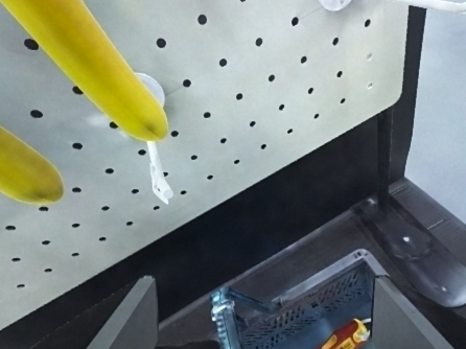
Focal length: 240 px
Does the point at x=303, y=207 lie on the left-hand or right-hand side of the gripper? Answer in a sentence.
Relative to my fingers, the point at x=303, y=207 is on my right.

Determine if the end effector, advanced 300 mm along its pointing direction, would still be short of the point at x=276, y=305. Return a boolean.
false

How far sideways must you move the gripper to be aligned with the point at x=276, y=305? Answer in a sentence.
Compared with the fingertips, the point at x=276, y=305 sits off to the side by 24 mm right.

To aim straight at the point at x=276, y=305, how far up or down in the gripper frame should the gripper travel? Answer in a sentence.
Viewed through the wrist-mounted camera, the point at x=276, y=305 is displaced vertically from the gripper's boresight by 126 mm down.

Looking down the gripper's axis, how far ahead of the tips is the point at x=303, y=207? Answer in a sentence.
In the pointing direction, the distance still to close between the jaws and the point at x=303, y=207 is 298 mm.

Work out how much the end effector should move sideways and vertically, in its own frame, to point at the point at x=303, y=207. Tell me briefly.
You'd move 86 mm right and 57 mm down.

